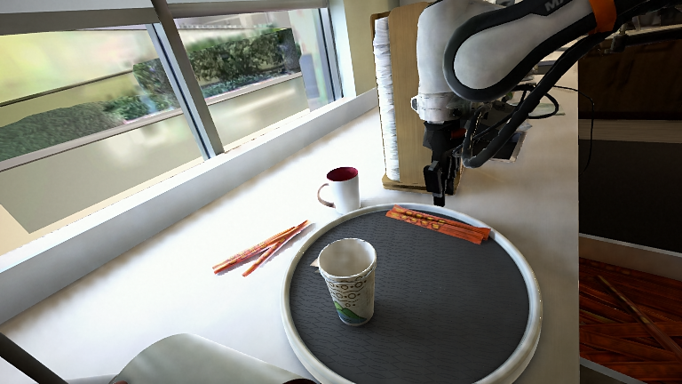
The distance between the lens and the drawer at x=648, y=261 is 59.9 cm.
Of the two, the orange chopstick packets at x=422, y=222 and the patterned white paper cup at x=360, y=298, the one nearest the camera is the patterned white paper cup.
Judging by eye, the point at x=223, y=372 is 14.4 cm from the camera.
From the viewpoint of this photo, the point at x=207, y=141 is 107.3 cm away.
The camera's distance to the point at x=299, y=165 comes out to 114.2 cm.
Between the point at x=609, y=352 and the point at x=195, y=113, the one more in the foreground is the point at x=609, y=352.
